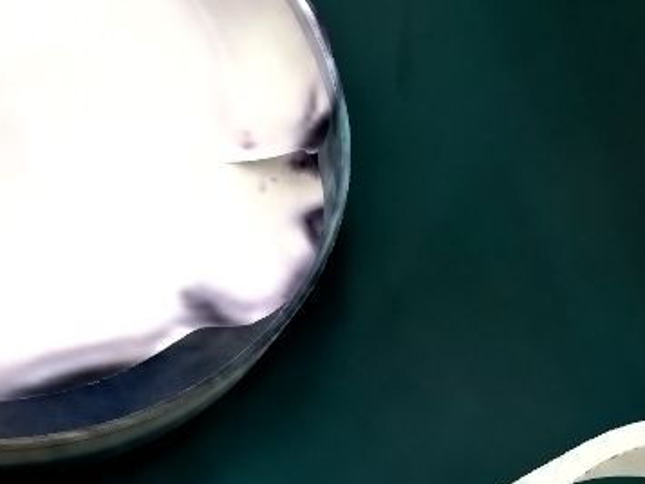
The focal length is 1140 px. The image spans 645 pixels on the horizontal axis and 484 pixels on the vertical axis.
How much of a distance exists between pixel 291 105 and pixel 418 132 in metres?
0.03

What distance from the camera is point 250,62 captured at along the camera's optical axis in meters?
0.22

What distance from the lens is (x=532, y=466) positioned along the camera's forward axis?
0.686ft

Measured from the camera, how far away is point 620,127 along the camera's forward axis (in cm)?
25.1

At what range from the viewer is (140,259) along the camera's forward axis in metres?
0.20

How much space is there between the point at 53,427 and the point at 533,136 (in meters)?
0.12

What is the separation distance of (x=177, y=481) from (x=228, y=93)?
0.07 m

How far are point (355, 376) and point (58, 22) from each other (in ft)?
0.27

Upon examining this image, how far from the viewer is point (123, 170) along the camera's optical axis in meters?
0.20

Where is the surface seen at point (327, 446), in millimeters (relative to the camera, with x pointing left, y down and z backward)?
(-1, 36, -199)

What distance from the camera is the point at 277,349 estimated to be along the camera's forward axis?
0.671 feet

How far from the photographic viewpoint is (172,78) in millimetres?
213

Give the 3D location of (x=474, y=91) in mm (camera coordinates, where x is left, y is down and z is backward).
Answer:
(-32, -32, -243)

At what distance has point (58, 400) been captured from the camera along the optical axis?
0.600 feet

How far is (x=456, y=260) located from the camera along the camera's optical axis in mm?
223

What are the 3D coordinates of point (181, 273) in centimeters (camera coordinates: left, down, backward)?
(2.3, 0.5, -19.5)
